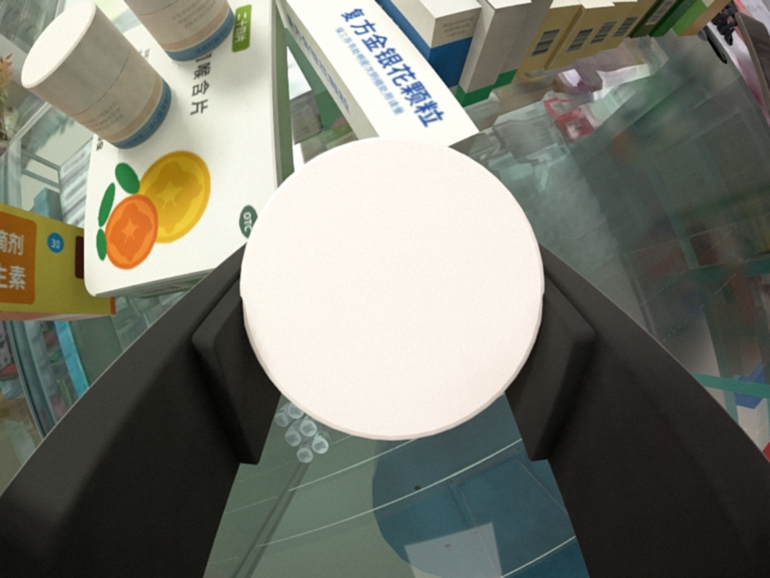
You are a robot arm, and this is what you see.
* **hand lateral shift for the medicine box near <570, 42> (millimeters; count right as positive):** 104
* **hand lateral shift for the pill bottle near <186, 24> (millimeters; count right as positive):** -89
* **hand lateral shift for the white medicine box near <498, 29> (millimeters; positive means right):** 45
